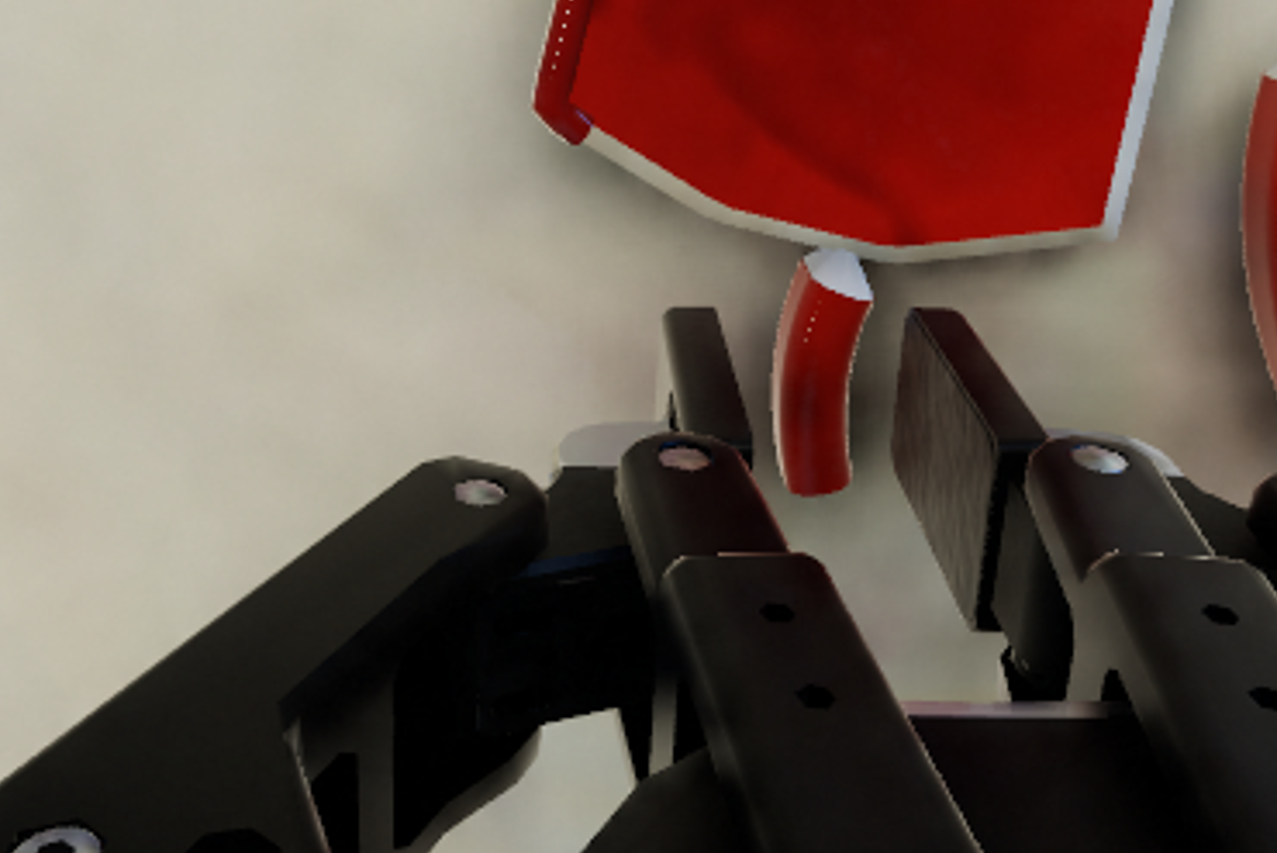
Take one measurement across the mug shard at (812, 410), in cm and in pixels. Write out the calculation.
True size ~ 3.3 cm
Opposite edges: (802, 496), (832, 252)
Size in the image = sqrt((832 - 802)**2 + (496 - 252)**2) = 246 px
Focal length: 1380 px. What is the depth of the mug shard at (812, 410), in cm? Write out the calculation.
Depth = focal length * true size / size in the image = 1380 * 3.3 / 246 = 18.5 cm
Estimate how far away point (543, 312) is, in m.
0.190
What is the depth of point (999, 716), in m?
0.096
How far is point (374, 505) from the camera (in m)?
0.115
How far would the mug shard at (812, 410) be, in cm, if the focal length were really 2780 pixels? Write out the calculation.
Depth = focal length * true size / size in the image = 2780 * 3.3 / 246 = 37.3 cm
